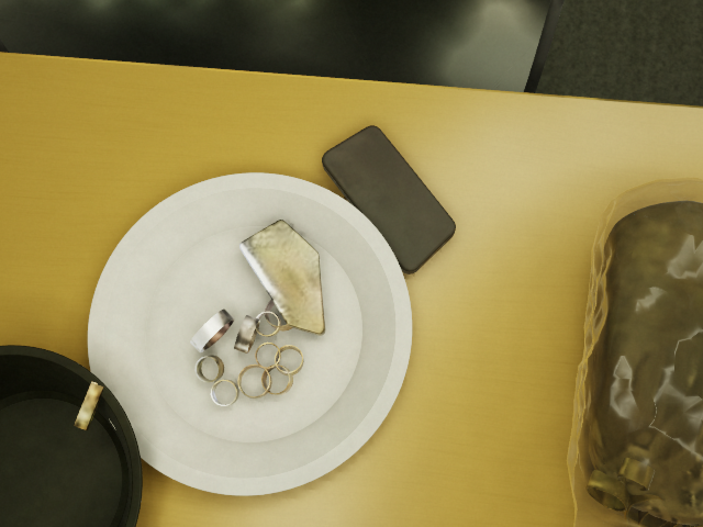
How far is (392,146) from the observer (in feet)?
1.984

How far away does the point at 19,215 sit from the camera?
0.618 m

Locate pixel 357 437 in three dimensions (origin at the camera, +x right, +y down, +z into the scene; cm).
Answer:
(0.4, 12.0, 55.1)

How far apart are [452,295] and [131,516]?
268 millimetres

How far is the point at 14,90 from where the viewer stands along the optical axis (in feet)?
2.105

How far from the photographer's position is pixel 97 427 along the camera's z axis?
577mm

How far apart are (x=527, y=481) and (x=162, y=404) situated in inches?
10.47

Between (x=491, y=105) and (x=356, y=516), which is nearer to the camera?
(x=356, y=516)

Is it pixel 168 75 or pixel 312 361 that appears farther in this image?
pixel 168 75

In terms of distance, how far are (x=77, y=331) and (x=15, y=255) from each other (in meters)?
0.078

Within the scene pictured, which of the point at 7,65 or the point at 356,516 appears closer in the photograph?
the point at 356,516

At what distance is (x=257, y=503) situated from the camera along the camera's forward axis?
0.566 m

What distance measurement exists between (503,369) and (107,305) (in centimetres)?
29.0

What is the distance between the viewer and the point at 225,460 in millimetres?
559

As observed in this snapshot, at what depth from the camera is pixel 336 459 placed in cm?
54.8

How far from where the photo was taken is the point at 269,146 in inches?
24.56

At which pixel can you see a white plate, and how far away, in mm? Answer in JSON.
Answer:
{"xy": [229, 370], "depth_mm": 584}

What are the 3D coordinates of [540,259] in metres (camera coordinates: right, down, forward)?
(0.141, -0.003, 0.597)
